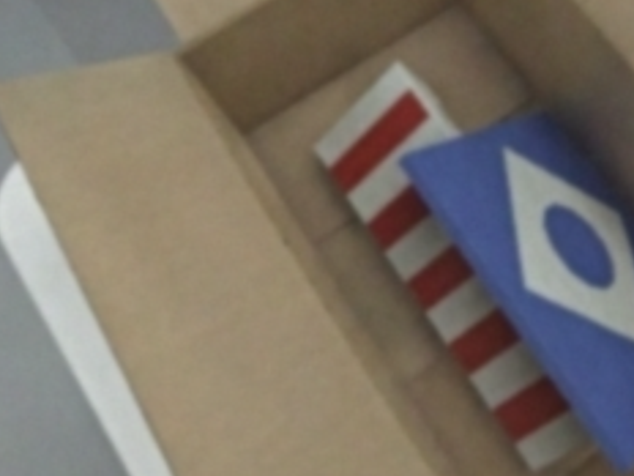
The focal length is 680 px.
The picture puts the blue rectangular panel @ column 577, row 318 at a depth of 24.5 cm.
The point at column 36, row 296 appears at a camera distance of 35.8 cm.
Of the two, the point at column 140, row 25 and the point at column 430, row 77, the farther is the point at column 140, row 25.
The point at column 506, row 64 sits 34.0 cm from the camera.
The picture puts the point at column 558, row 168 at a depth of 30.1 cm.
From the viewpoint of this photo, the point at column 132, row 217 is 22.3 cm away.
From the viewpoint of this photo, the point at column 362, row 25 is 31.3 cm away.
